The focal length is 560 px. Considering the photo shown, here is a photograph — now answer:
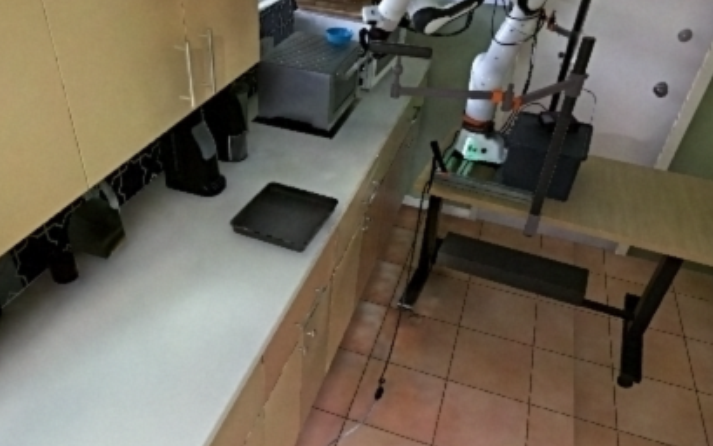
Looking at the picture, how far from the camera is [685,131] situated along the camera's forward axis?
293.0 centimetres

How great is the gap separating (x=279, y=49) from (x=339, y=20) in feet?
1.246

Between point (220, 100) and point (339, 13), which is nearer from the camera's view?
point (220, 100)

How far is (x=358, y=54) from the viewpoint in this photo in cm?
233.7

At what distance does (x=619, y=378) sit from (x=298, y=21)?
2.128 meters

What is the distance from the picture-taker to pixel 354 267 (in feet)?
7.628

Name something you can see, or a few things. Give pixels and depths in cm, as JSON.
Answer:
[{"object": "silver toaster oven", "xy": [314, 82], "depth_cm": 212.7}, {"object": "black tray", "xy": [293, 209], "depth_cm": 178.7}]

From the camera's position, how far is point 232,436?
49.45 inches

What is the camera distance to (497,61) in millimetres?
2178

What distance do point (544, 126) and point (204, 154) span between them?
136.4 centimetres

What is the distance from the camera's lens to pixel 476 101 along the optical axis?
2314mm

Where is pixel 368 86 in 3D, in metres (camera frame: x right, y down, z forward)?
(0.050, -0.622, 2.605)

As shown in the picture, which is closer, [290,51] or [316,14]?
[290,51]

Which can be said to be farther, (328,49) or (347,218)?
(328,49)

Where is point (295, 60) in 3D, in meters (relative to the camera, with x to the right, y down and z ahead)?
(-0.239, -0.622, 2.177)

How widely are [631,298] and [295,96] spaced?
6.324 feet

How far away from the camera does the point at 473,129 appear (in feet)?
7.744

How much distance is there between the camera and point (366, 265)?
2.641m
